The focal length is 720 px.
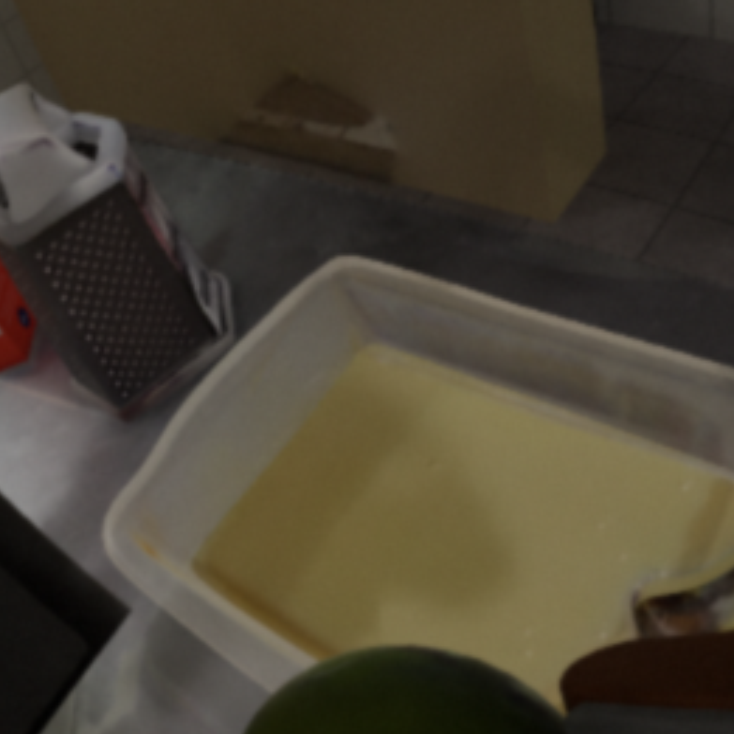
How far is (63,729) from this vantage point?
1.050ft

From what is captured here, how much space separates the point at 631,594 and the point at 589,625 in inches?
0.80

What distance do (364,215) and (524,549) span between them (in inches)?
11.83

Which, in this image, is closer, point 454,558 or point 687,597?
point 687,597

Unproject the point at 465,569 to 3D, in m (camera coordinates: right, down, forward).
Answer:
(0.038, 0.083, 0.282)

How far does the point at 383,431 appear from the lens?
0.338 meters

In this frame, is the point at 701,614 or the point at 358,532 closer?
the point at 701,614

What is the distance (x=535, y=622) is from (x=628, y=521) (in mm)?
56

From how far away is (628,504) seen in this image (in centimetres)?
27.6

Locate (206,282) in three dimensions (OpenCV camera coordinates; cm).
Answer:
(-10.7, -5.4, 46.5)

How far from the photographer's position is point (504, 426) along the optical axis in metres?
0.319

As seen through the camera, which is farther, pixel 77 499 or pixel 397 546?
pixel 77 499

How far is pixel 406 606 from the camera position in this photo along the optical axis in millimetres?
279

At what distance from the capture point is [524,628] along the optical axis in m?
0.258

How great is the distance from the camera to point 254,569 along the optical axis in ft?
1.020

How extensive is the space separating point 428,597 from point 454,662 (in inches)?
7.95

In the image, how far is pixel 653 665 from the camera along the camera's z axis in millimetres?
72
